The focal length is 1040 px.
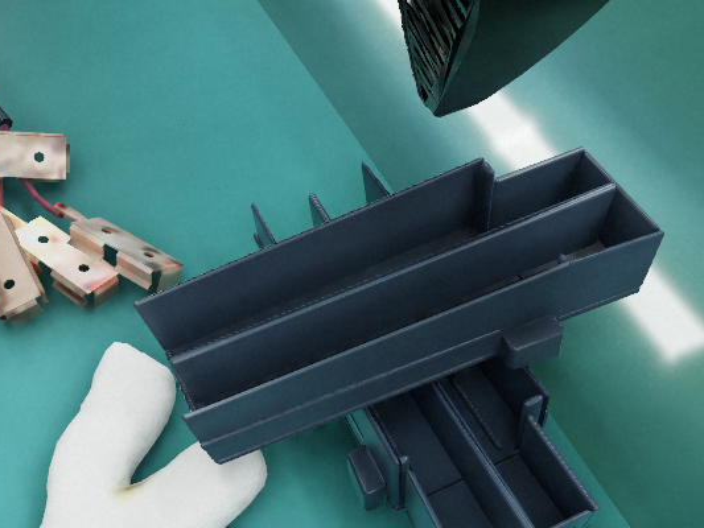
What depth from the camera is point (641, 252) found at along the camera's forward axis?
276 millimetres

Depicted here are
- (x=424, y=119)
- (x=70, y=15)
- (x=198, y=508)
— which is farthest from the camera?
(x=70, y=15)

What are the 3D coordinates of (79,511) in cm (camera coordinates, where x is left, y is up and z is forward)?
(7.1, -6.5, 27.1)

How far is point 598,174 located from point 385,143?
0.338ft

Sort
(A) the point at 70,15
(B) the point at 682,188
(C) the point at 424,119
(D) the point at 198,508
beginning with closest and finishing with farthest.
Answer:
(D) the point at 198,508, (B) the point at 682,188, (C) the point at 424,119, (A) the point at 70,15

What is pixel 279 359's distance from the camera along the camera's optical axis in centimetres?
27.1

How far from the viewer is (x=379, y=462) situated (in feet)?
0.90

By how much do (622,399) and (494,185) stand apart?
0.07 m

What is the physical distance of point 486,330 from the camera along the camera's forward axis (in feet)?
0.87

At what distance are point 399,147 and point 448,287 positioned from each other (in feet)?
0.34

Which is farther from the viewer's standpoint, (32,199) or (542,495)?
(32,199)

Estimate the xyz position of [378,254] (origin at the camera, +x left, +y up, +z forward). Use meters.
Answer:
(-0.008, 0.003, 0.295)

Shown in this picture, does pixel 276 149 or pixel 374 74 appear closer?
pixel 276 149

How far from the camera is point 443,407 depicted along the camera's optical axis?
0.27 m

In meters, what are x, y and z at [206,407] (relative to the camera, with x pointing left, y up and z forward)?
(0.034, -0.033, 0.241)

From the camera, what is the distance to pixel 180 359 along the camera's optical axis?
25.4 cm

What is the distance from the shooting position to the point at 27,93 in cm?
40.1

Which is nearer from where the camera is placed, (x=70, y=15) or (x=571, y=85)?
(x=571, y=85)

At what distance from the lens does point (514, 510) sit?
0.830 feet

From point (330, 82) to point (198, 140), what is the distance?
57mm

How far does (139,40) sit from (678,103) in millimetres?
212

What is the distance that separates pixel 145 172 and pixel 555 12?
0.25m

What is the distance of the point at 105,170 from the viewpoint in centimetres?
37.1
